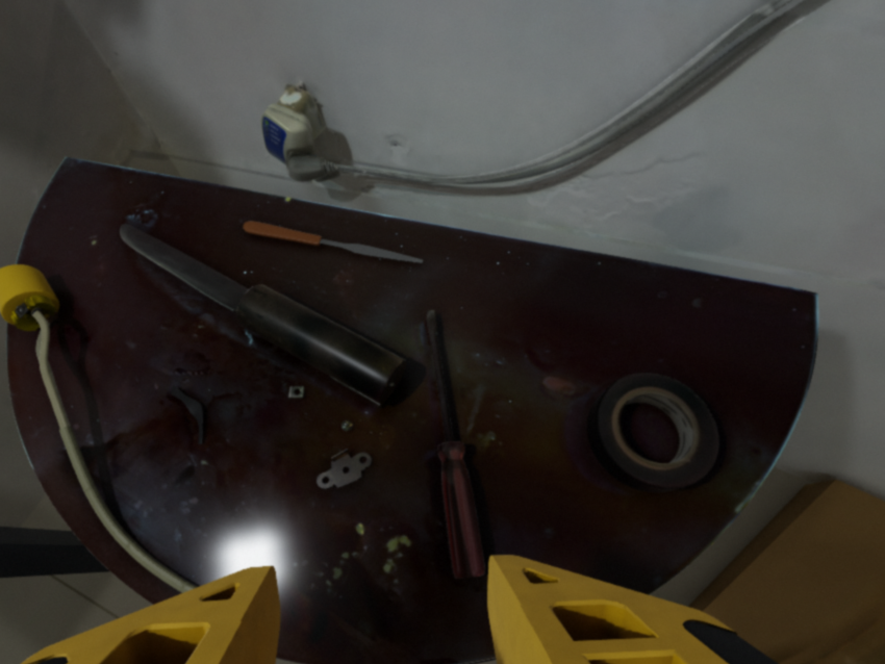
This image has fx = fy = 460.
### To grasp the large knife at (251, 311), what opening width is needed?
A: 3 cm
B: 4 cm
A

